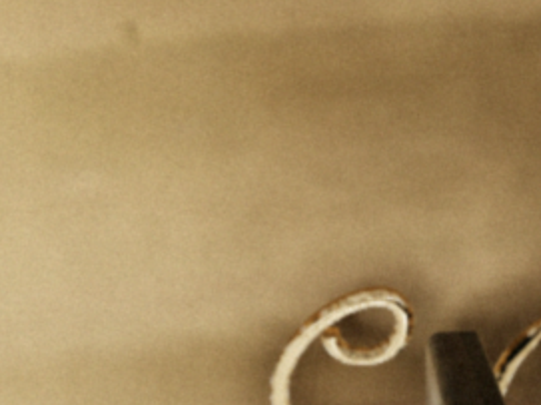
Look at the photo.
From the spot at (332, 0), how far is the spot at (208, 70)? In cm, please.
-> 1.9 centimeters.
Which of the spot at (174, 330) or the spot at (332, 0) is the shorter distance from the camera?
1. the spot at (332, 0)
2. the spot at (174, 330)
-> 1
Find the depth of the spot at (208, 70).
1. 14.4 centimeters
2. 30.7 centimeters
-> 1
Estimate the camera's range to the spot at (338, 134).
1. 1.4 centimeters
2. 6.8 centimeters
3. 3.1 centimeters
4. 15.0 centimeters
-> 4
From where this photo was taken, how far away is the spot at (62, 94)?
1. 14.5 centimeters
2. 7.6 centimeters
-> 1
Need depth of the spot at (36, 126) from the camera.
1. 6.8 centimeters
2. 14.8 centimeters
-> 2
